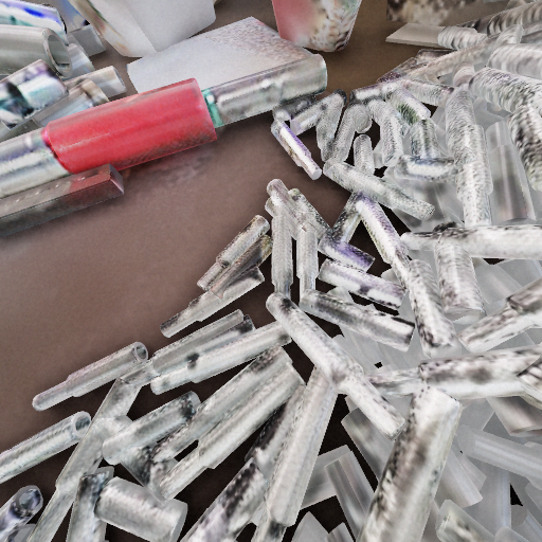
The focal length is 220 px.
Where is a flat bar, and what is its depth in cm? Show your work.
Pixel: (69, 188)
Edges: (52, 182), (64, 214)
Apparent span = sqrt((64 - 52)^2 + (214 - 182)^2) = 34 px
Real span ≈ 1.8 cm
Depth = focal length * real span / apparent span = 220 * 1.8 / 34 = 11.6 cm
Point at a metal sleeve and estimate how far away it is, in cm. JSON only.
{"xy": [390, 151], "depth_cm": 10.0}
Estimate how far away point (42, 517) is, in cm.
6.4
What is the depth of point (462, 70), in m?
0.12
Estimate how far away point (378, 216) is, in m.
0.09
